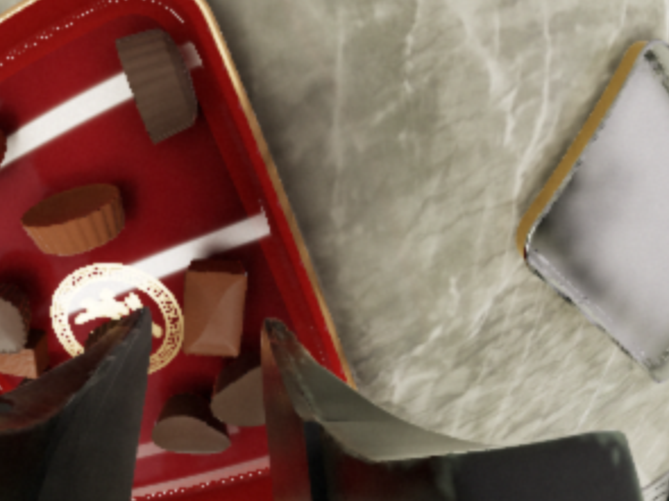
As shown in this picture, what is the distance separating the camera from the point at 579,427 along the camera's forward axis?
0.274 metres

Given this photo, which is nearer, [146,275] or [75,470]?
[75,470]

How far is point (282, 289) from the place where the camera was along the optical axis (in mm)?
179

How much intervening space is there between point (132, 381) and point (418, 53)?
139mm

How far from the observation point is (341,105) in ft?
0.515

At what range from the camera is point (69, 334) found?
6.67 inches

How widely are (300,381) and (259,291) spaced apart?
8.8 cm

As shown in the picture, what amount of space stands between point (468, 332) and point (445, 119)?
0.099 metres

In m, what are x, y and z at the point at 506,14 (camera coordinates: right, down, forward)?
(0.068, -0.086, 0.154)

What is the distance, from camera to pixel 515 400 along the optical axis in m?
0.243

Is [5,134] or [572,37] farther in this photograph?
[572,37]

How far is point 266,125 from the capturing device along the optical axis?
155 millimetres

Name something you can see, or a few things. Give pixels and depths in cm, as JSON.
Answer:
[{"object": "shallow rectangular tray", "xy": [663, 252], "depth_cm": 22.2}, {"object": "brown rectangular chocolate", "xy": [218, 325], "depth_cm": 16.8}, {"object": "dark chocolate", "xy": [173, 96], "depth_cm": 12.3}]

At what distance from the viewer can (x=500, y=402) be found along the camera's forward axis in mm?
241

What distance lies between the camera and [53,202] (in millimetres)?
141

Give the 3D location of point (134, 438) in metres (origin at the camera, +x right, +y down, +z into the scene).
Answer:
(-0.052, 0.051, 0.111)

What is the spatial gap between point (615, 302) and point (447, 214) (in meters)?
0.127

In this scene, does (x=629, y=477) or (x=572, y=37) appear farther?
(x=572, y=37)
